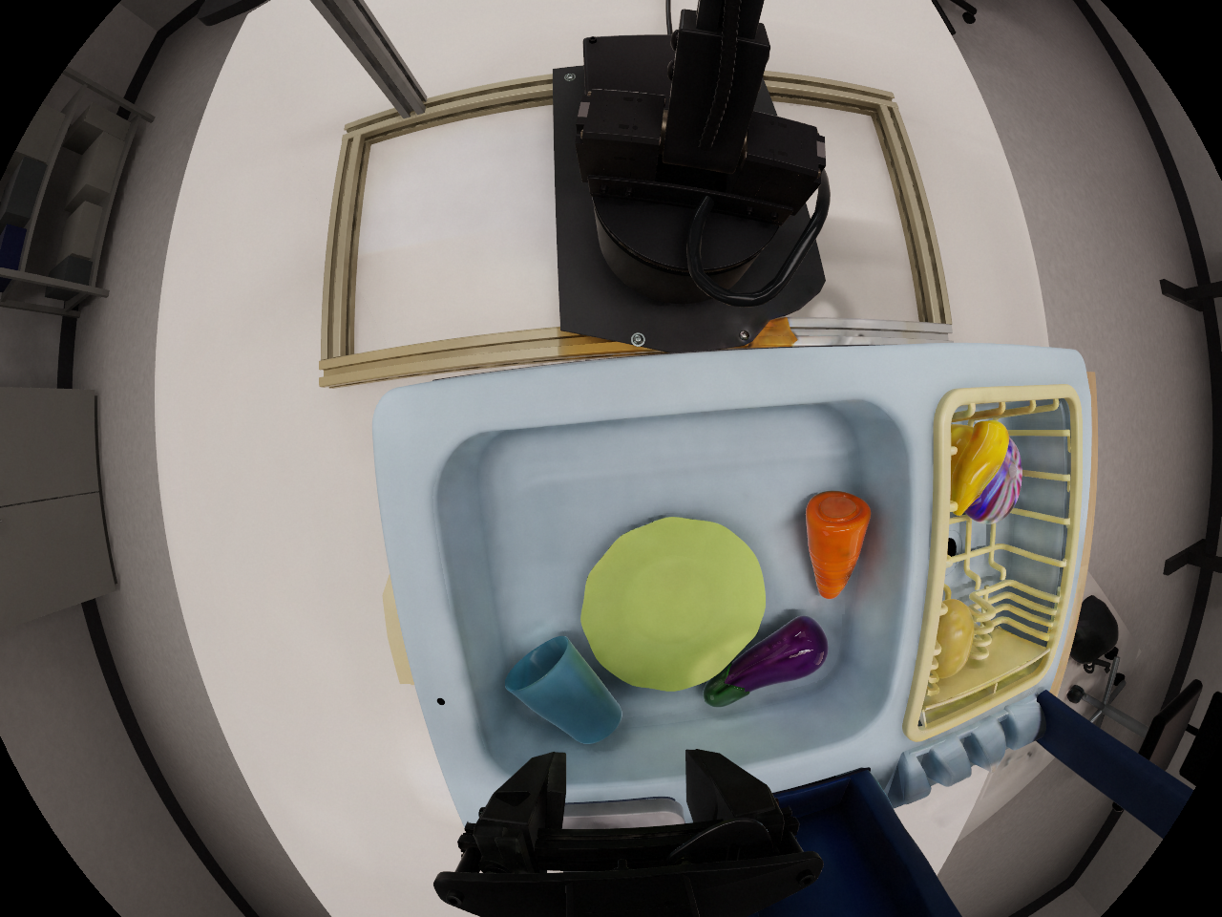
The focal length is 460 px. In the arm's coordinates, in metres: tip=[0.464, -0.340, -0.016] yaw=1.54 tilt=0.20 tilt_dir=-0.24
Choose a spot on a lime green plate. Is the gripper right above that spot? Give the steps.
Lime green plate: pixel (683, 607)
Going straight down, the gripper lands at: (628, 680)
Offset right in the picture ~ 0.025 m
Offset up in the picture ~ 0.042 m
Picture right, in the arm's axes = (cos(yaw), sin(yaw)) = (cos(1.54), sin(1.54)) = (0.031, 1.000)
Picture up, in the arm's axes = (-sin(yaw), cos(yaw)) = (-1.000, 0.031)
Move = offset right * picture right + offset up * picture up = 0.025 * (0.031, 1.000) + 0.042 * (-1.000, 0.031) = (-0.041, 0.026) m
Target = tip + move = (0.464, -0.340) + (-0.041, 0.026) = (0.423, -0.314) m
Distance to move = sqrt((-0.041)**2 + 0.026**2) = 0.049 m
Lined up (within 0.02 m)? 0.049 >= 0.02, so no
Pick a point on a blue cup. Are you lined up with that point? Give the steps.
Blue cup: pixel (589, 721)
Going straight down, the gripper lands at: (628, 680)
Offset right in the picture ~ -0.018 m
Offset up in the picture ~ -0.005 m
Picture right, in the arm's axes = (cos(yaw), sin(yaw)) = (cos(1.54), sin(1.54)) = (0.031, 1.000)
Picture up, in the arm's axes = (-sin(yaw), cos(yaw)) = (-1.000, 0.031)
Move = offset right * picture right + offset up * picture up = -0.018 * (0.031, 1.000) + (-0.005) * (-1.000, 0.031) = (0.004, -0.018) m
Target = tip + move = (0.464, -0.340) + (0.004, -0.018) = (0.468, -0.358) m
Distance to move = sqrt(0.004**2 + (-0.018)**2) = 0.018 m
Lined up (within 0.02 m)? 0.018 < 0.02, so yes
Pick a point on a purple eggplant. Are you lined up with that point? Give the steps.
Purple eggplant: pixel (797, 636)
Going straight down, the gripper lands at: (628, 680)
Offset right in the picture ~ 0.075 m
Offset up in the picture ~ 0.033 m
Picture right, in the arm's axes = (cos(yaw), sin(yaw)) = (cos(1.54), sin(1.54)) = (0.031, 1.000)
Picture up, in the arm's axes = (-sin(yaw), cos(yaw)) = (-1.000, 0.031)
Move = offset right * picture right + offset up * picture up = 0.075 * (0.031, 1.000) + 0.033 * (-1.000, 0.031) = (-0.031, 0.076) m
Target = tip + move = (0.464, -0.340) + (-0.031, 0.076) = (0.433, -0.264) m
Distance to move = sqrt((-0.031)**2 + 0.076**2) = 0.082 m
Lined up (within 0.02 m)? 0.082 >= 0.02, so no
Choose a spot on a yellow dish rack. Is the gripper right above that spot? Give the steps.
Yellow dish rack: pixel (1011, 666)
Going straight down, the gripper lands at: (628, 680)
Offset right in the picture ~ 0.202 m
Offset up in the picture ~ 0.007 m
Picture right, in the arm's axes = (cos(yaw), sin(yaw)) = (cos(1.54), sin(1.54)) = (0.031, 1.000)
Picture up, in the arm's axes = (-sin(yaw), cos(yaw)) = (-1.000, 0.031)
Move = offset right * picture right + offset up * picture up = 0.202 * (0.031, 1.000) + 0.007 * (-1.000, 0.031) = (-0.001, 0.202) m
Target = tip + move = (0.464, -0.340) + (-0.001, 0.202) = (0.463, -0.138) m
Distance to move = sqrt((-0.001)**2 + 0.202**2) = 0.202 m
Lined up (within 0.02 m)? 0.202 >= 0.02, so no
